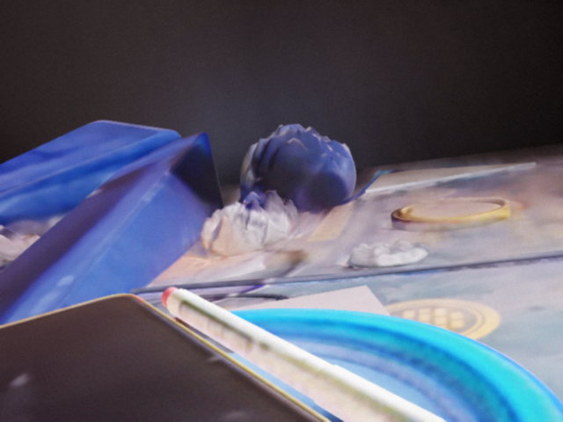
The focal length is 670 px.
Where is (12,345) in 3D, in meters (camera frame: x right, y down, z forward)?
(-0.087, 0.044, 0.219)

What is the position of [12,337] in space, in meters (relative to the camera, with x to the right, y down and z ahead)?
(-0.091, 0.043, 0.227)

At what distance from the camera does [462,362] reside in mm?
174

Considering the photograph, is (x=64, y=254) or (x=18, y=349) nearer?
(x=18, y=349)

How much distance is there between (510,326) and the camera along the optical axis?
74.2 centimetres

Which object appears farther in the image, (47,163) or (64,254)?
(47,163)

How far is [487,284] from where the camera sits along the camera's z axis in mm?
904

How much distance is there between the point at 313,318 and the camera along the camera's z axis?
0.23 m

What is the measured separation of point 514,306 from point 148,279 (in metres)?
0.66

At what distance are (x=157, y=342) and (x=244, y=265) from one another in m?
1.03

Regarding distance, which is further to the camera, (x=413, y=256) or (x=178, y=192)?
(x=178, y=192)

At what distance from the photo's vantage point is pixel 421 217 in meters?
1.37

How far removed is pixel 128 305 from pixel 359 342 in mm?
87

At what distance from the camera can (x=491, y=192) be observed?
1613mm

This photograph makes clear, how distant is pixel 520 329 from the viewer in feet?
2.40

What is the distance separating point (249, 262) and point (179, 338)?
1.04 metres

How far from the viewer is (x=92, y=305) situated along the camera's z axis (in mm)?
250

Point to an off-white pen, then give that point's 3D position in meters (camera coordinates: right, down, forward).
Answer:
(361, 397), at (0.019, 0.044, 0.157)
